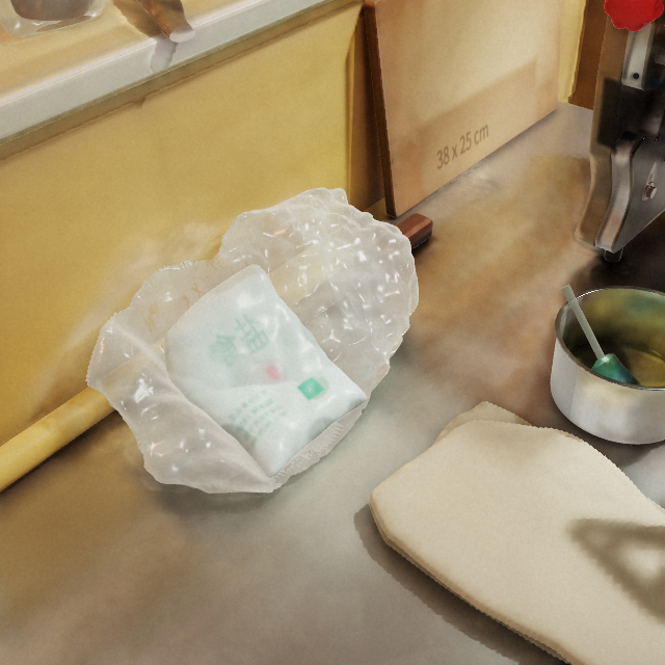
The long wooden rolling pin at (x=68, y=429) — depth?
27 inches, roughly.
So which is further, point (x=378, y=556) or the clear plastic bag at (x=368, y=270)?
The clear plastic bag at (x=368, y=270).
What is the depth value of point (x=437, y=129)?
Roughly 37 inches from the viewpoint.
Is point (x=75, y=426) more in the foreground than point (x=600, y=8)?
Yes.
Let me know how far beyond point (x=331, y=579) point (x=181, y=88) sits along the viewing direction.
About 4 inches.
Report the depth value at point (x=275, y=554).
It's 24 inches away.
